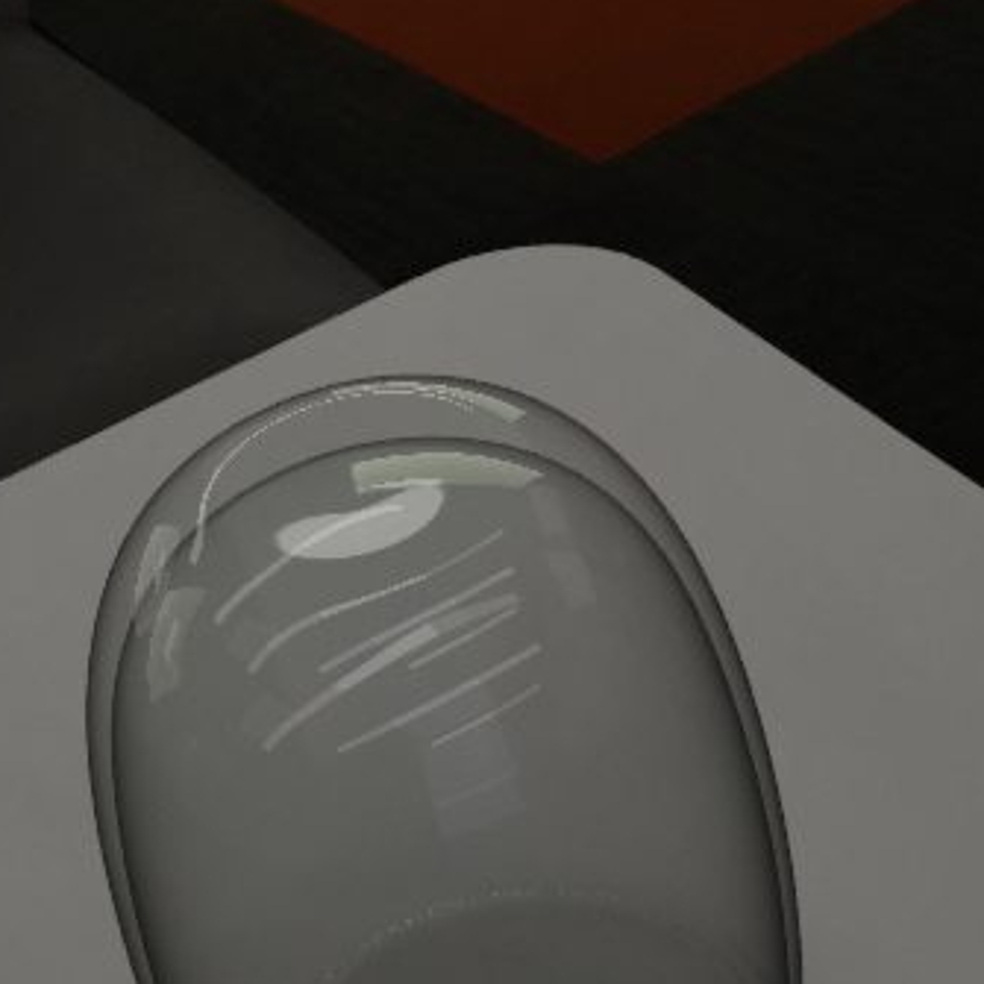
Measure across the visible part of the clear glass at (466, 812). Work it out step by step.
Physical size ≈ 8.2 cm
Edge pixels: (94, 812), (783, 812)
Apparent size = 783 − 94 = 689 px
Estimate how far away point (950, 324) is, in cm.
151.0
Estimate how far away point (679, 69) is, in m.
1.889
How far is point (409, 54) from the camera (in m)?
2.015
